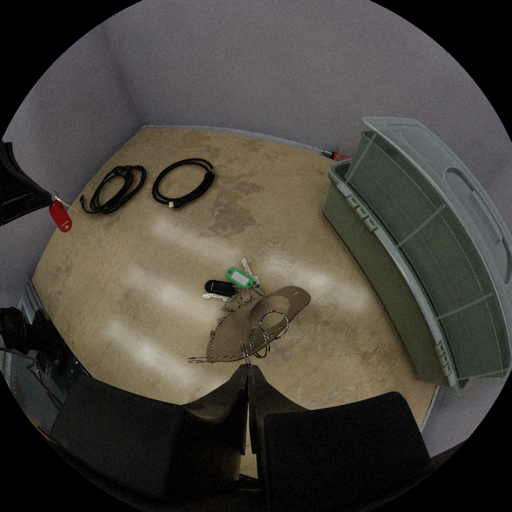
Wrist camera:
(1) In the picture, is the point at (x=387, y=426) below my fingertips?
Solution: Yes.
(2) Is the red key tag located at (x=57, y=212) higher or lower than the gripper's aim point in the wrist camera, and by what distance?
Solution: Go 97 mm up.
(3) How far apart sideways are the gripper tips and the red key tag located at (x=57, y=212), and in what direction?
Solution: 255 mm left to line up with the red key tag located at (x=57, y=212).
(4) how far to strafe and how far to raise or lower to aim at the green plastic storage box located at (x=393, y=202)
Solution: Translate 164 mm right and 92 mm up.
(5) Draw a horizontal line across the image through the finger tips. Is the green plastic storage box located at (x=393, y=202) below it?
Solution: No.
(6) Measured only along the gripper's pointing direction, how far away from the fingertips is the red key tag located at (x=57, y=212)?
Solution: Something like 85 mm.
